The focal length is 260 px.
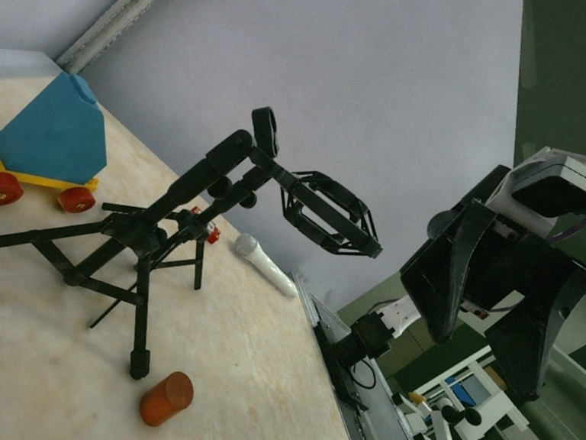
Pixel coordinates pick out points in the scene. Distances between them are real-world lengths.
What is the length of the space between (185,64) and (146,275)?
0.495 meters

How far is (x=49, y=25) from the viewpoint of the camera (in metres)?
0.379

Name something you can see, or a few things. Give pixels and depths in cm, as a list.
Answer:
- wooden cylinder [176,389]: 21.4 cm
- white microphone [245,245]: 55.8 cm
- black microphone tripod [207,169]: 19.4 cm

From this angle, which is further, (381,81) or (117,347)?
(381,81)

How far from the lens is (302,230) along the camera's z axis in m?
0.176

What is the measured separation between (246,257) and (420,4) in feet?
2.244

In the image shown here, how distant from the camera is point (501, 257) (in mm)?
238

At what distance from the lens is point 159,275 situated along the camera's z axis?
1.073 ft

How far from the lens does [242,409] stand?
0.303 m

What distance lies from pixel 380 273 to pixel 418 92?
61.9 centimetres

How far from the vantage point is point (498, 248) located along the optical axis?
0.254m

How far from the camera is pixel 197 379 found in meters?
0.276

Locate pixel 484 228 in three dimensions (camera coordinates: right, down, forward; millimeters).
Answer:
(163, 7, 221)

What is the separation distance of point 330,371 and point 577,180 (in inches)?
22.39

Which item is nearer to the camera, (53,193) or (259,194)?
(53,193)

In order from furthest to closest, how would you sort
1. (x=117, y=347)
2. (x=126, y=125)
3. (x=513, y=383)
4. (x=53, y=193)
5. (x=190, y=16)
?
(x=126, y=125), (x=190, y=16), (x=53, y=193), (x=117, y=347), (x=513, y=383)

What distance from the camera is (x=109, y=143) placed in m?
0.419

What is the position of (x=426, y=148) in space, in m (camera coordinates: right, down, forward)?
(0.392, -0.210, 0.763)
